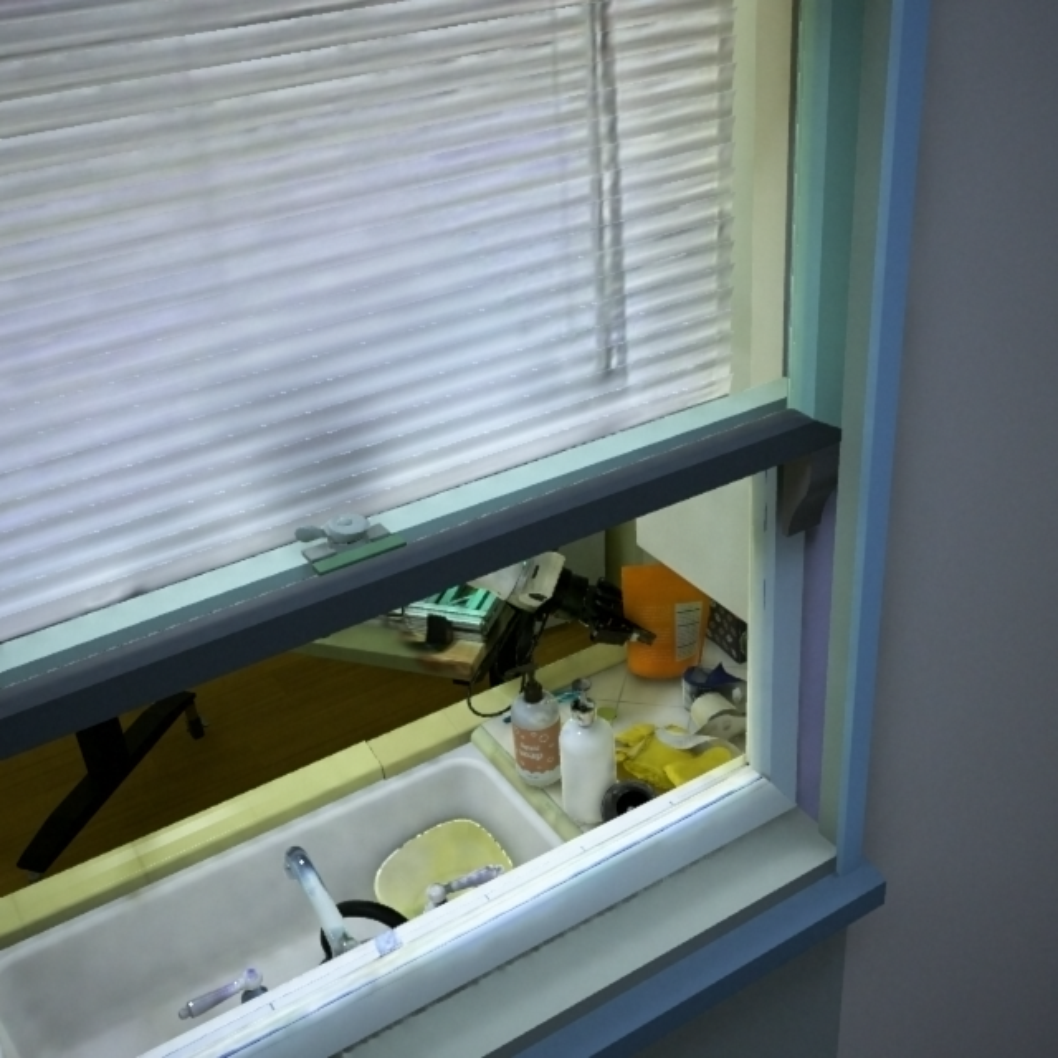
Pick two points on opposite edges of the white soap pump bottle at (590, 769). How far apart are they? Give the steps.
Actual size ≈ 7.3 cm
Edges: (560, 771), (616, 768)
Apparent size = √((616 − 560)² + (771 − 768)²) = 56 px
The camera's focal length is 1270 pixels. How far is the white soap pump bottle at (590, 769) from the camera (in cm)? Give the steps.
Distance = focal length × actual size / apparent size = 1270 × 7.3 / 56 = 165.6 cm
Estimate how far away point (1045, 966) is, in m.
1.62
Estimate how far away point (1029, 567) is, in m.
1.22
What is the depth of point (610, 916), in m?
1.20
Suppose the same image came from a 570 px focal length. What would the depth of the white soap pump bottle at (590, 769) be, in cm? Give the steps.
Distance = focal length × actual size / apparent size = 570 × 7.3 / 56 = 74.3 cm
